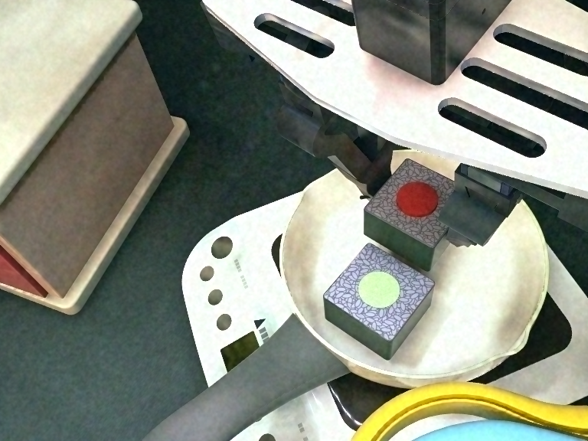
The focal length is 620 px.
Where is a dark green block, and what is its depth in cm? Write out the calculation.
Pixel: (370, 298)
Endpoints: (341, 274), (416, 324)
Span in the image = √((416 - 341)² + (324 - 274)²) = 90 px
True span ≈ 4.1 cm
Depth = focal length · true span / span in the image = 620 · 4.1 / 90 = 28.2 cm
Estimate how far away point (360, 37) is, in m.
0.179
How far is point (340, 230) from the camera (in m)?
0.320
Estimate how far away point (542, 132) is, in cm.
16.2
